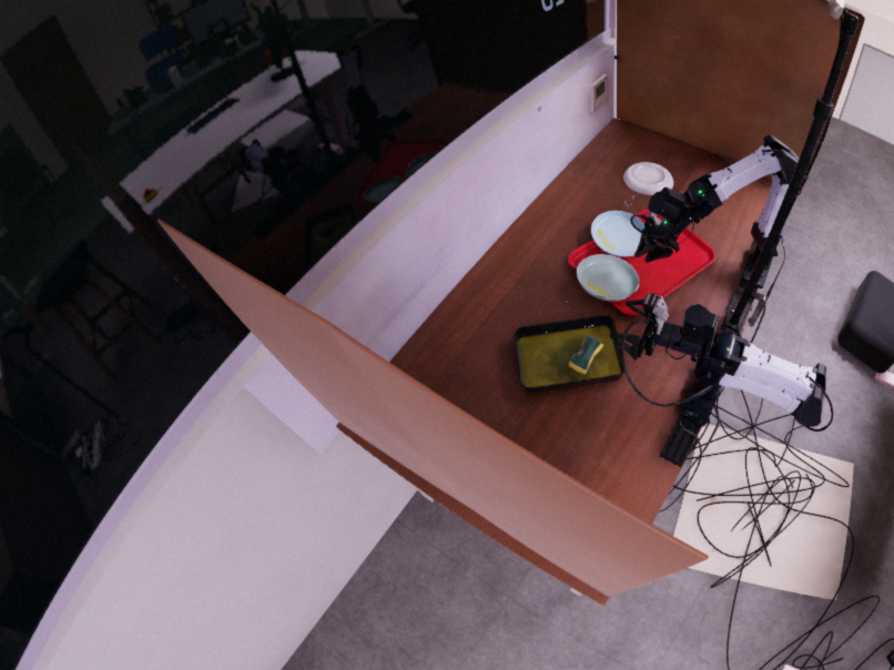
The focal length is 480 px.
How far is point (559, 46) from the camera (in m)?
1.371
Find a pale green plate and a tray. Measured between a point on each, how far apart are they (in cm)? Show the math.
Pale green plate: pixel (608, 280), depth ~ 137.0 cm
Tray: pixel (542, 353), depth ~ 126.5 cm
Gap in the image plane ~ 28.9 cm
Depth gap = 137.0 - 126.5 = 10.5 cm
Total distance = sqrt(gap in the image plane**2 + depth gap**2) = sqrt(28.9**2 + 10.5**2) = 30.7 cm
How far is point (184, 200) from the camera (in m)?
0.650
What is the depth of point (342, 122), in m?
0.862
